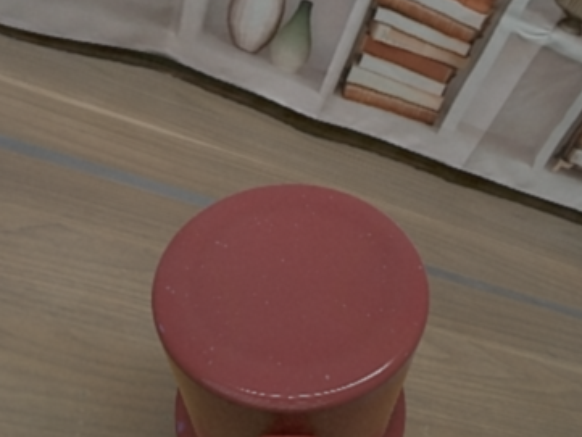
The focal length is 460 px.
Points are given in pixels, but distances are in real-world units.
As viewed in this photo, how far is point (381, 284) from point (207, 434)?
0.070 m

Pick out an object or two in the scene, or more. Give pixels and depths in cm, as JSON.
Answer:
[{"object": "red cup", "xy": [292, 426], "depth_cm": 12.2}]

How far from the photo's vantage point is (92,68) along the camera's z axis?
0.534m

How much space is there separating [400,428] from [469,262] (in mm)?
351

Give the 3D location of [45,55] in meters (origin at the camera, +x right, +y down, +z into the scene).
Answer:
(-0.278, -0.186, 0.518)

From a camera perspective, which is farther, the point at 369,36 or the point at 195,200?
the point at 369,36

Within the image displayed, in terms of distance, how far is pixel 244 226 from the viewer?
0.516 ft

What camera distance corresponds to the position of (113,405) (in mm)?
260

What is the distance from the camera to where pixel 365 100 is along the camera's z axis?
0.570 meters

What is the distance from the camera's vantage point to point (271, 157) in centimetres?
52.2

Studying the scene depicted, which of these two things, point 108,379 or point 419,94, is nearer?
point 108,379

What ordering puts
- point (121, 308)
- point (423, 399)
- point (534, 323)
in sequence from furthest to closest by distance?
1. point (534, 323)
2. point (423, 399)
3. point (121, 308)

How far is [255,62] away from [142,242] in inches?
11.74

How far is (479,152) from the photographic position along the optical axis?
0.603m

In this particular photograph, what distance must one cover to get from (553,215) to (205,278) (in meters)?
0.689

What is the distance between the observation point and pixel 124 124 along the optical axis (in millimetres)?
467

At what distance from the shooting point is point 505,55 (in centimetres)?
53.6

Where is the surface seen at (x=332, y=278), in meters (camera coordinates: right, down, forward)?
(0.013, 0.017, 0.142)
